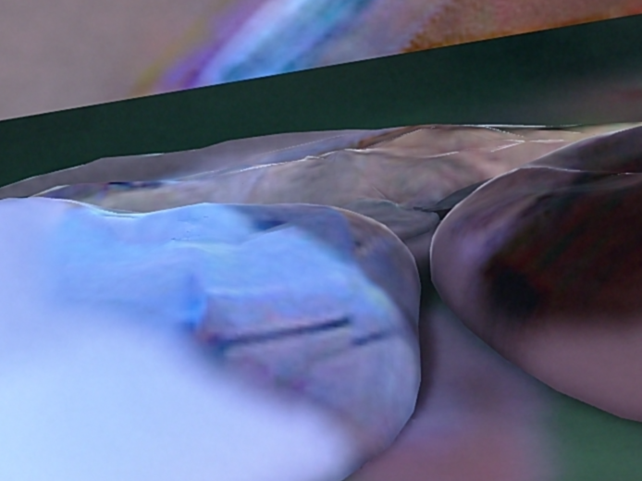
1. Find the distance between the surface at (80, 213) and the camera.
Roughly 49.1 centimeters.
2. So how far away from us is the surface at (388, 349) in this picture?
Roughly 42.1 centimeters.
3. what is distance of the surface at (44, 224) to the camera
Roughly 49.1 centimeters.
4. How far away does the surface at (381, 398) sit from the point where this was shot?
Roughly 40.6 centimeters.
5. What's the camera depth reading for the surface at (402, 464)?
Roughly 39.3 centimeters.
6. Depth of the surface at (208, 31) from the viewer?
Roughly 51.9 centimeters.
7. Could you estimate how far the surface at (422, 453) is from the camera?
Roughly 39.6 centimeters.
